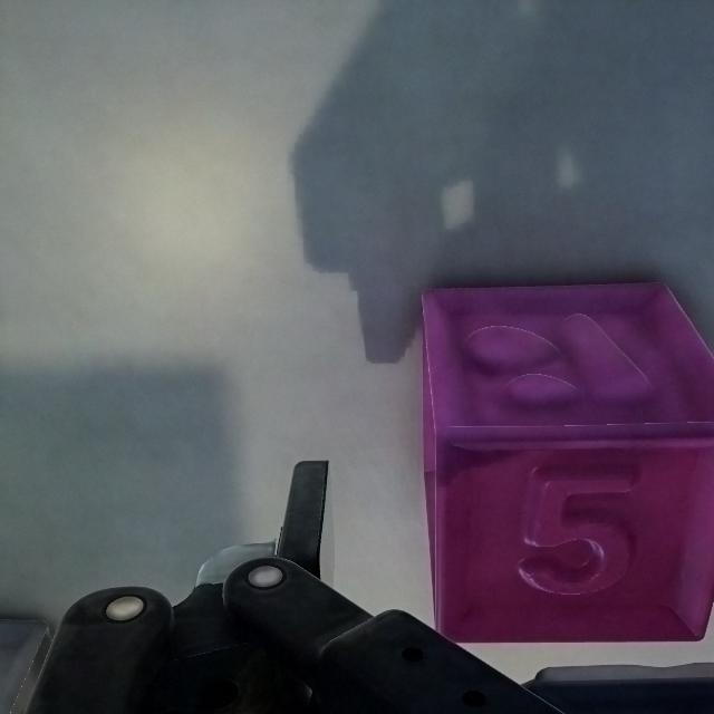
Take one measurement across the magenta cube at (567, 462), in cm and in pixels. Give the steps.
Actual size ≈ 7.5 cm
Edges: (567, 285), (569, 642)
Size in the image = √((569 - 567)² + (642 - 285)²) = 357 px
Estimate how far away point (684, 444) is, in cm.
13.6
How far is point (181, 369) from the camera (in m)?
0.193
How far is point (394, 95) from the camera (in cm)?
15.7
